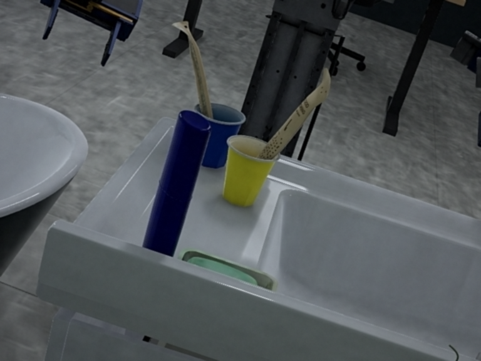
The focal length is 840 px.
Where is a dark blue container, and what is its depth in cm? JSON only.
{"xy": [170, 214], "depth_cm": 87.0}
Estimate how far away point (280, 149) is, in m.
1.102
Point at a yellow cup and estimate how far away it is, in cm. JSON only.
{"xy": [242, 150], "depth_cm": 115.8}
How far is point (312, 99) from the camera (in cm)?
108.8
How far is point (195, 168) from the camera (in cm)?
85.0
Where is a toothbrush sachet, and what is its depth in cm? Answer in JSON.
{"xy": [291, 125], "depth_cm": 110.1}
